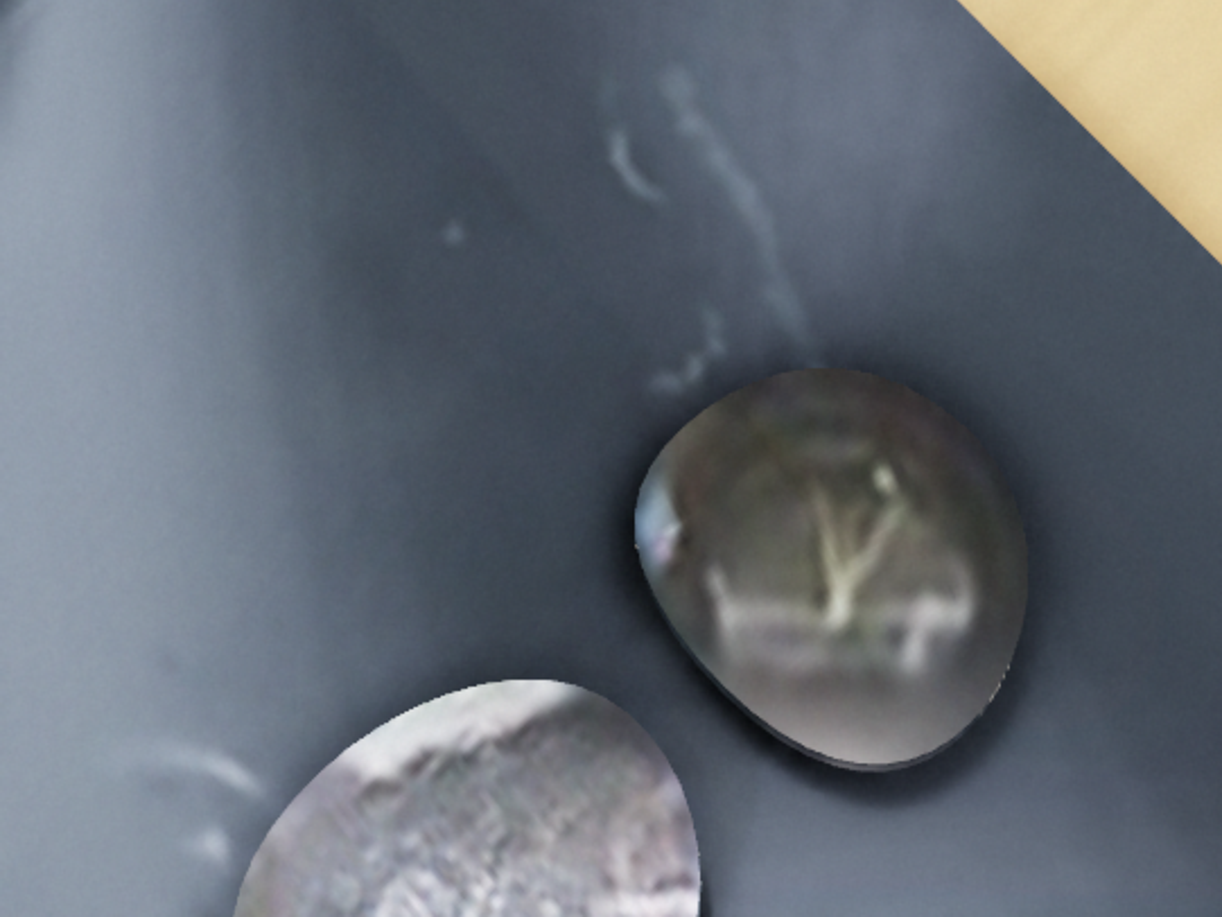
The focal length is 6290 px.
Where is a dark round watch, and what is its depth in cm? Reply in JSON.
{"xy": [897, 601], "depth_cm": 53.5}
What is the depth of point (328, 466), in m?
0.544
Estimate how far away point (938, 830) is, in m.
0.540
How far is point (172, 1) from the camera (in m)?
0.550
